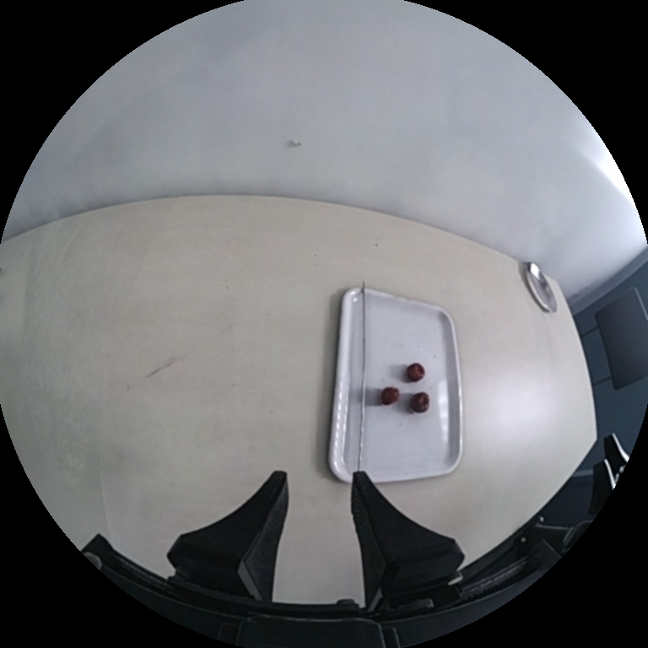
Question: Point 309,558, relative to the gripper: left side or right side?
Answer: Left.

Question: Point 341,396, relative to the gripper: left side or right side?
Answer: Right.

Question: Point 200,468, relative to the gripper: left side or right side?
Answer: Left.

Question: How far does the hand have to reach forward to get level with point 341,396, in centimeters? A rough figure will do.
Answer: 16 centimeters.

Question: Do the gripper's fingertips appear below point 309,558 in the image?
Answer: No.

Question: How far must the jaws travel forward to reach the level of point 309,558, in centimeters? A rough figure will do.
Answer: 6 centimeters.

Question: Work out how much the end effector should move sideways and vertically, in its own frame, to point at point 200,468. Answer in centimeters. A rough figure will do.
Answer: Left 14 centimeters, then down 8 centimeters.

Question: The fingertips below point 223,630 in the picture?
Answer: No.

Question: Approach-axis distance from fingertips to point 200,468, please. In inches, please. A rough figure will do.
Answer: 4 inches.

